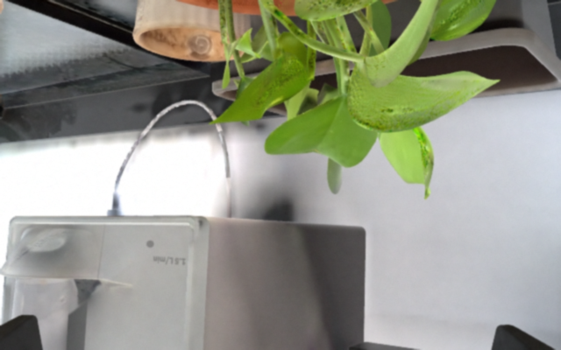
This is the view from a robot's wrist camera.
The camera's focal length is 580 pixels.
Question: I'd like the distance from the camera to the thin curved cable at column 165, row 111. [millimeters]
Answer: Looking through the camera, the thin curved cable at column 165, row 111 is about 913 millimeters away.

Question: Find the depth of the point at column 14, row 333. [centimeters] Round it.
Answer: The camera is separated from the point at column 14, row 333 by 10 centimeters.

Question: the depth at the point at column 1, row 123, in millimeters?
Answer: The point at column 1, row 123 sits 1184 millimeters from the camera.

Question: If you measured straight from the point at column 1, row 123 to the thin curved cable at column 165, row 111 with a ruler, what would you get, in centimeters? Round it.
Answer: The vector from the point at column 1, row 123 to the thin curved cable at column 165, row 111 has a length of 47 centimeters.

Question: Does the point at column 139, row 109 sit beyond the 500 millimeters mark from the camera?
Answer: Yes

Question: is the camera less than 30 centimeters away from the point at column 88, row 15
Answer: No

